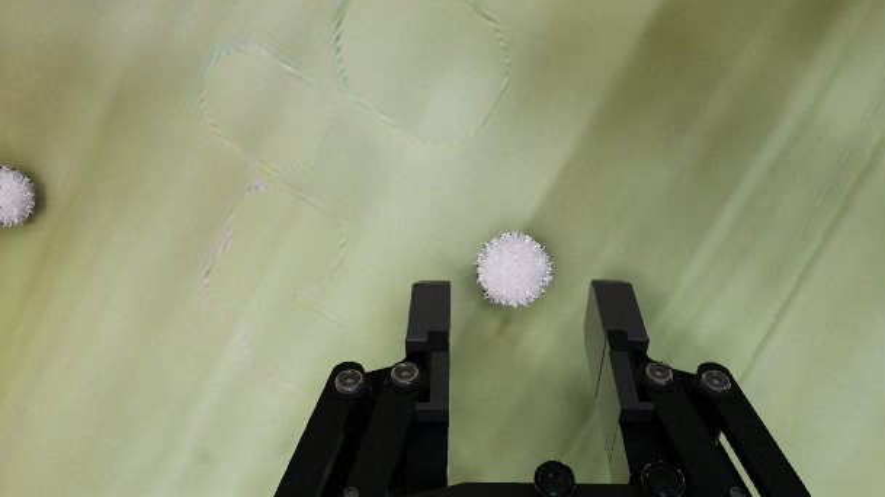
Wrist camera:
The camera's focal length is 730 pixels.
How much lateral travel brings the tool tip in line with the small pale pom pom at (503, 278)?

Left: 0.3 centimetres

Report the distance the small pale pom pom at (503, 278) lies ahead of the fingertips along the gripper's heading.

1.3 centimetres

Estimate how much forward motion is left before the fingertips draw even with pixel (536, 116).

4.4 centimetres

What about pixel (515, 47), within 10 centimetres of the jaw tips? Return a boolean.

True

how far forward along the gripper's pointing direction is pixel (523, 314) relative to the finger tips

2.0 centimetres

